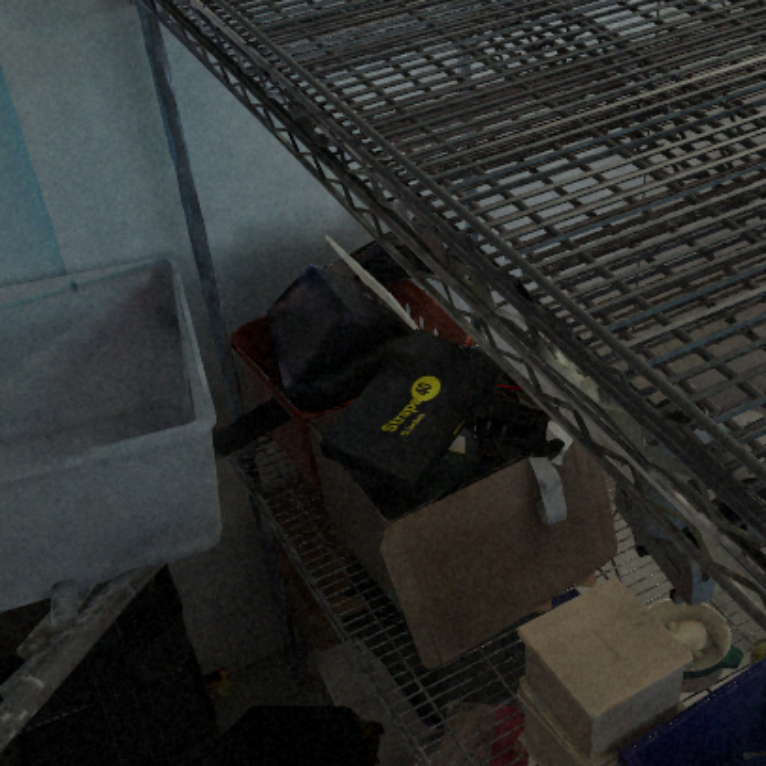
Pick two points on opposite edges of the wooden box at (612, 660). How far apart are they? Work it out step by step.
True span ≈ 18.6 cm
Edge pixels: (539, 711), (662, 626)
Span in the image = √((662 - 539)² + (711 - 626)²) = 150 px
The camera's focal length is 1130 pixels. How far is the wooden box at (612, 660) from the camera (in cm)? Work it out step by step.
Distance from the camera = focal length · true span / span in the image = 1130 · 18.6 / 150 = 140.1 cm
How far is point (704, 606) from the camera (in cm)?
156.6
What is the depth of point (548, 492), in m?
1.579
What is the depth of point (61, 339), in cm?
177.8
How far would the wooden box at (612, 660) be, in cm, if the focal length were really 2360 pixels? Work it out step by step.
Distance from the camera = focal length · true span / span in the image = 2360 · 18.6 / 150 = 292.6 cm
